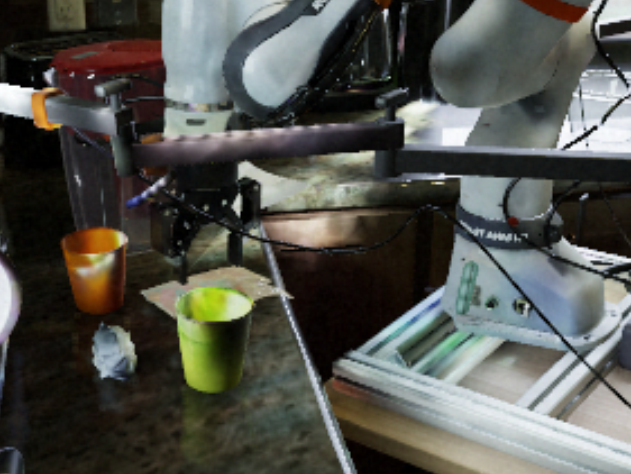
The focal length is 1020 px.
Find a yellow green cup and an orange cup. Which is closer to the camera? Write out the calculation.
Yellow green cup: pixel (200, 335), depth ~ 99.9 cm
Orange cup: pixel (93, 284), depth ~ 117.9 cm
Depths: 99.9 < 117.9
Answer: yellow green cup
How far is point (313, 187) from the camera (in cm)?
157.1
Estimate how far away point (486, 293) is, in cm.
127.0
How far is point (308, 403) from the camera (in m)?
1.010
